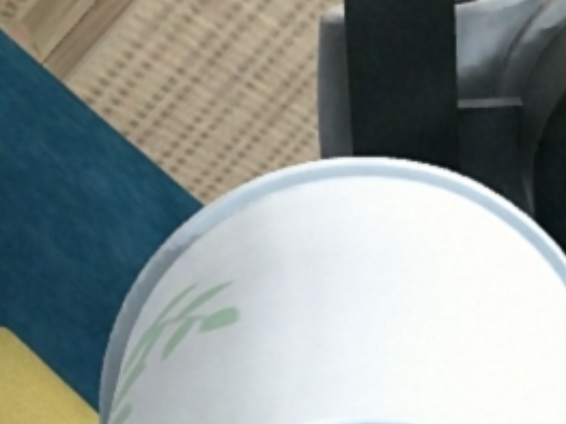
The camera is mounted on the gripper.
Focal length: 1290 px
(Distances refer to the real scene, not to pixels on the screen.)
I'm wondering how far pixel (440, 386) is from pixel (231, 336). No need to be exact.
Answer:
3 cm.
Measure pixel (476, 91) to pixel (46, 74), straight line. No need to be exact.
Answer:
69 cm.
Pixel (476, 91) and pixel (231, 336): which one is nearer to the camera?
Answer:
Pixel (231, 336).
Depth of pixel (345, 125) from the viewer? No need to be exact.
Answer:
33 cm.
Is pixel (440, 386) or pixel (341, 20) the nearer one?
Answer:
Pixel (440, 386).
Please tell me the depth of pixel (46, 74) as seen from the camera. No need to be exact.
Answer:
98 cm.
